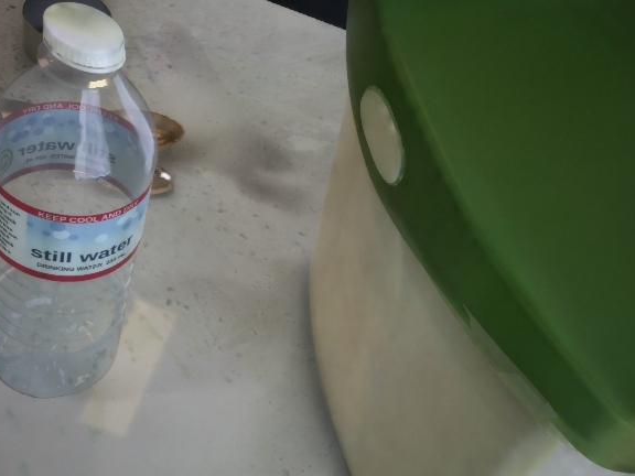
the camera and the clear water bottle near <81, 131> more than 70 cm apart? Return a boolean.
false
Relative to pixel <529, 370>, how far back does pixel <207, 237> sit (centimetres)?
26.1 cm
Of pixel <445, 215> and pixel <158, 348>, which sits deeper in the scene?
pixel <158, 348>
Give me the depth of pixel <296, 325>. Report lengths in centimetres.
50.5 cm
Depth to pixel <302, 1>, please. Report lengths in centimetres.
198.1 cm
